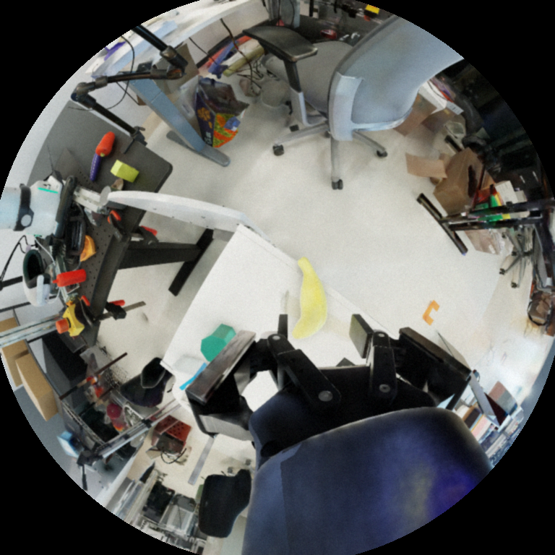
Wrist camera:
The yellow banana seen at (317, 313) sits 21 centimetres from the camera.
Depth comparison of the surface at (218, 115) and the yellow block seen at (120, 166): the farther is the surface at (218, 115).
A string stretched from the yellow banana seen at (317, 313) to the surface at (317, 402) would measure 15 centimetres.
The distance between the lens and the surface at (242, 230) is 23 centimetres.
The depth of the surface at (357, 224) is 101 centimetres.
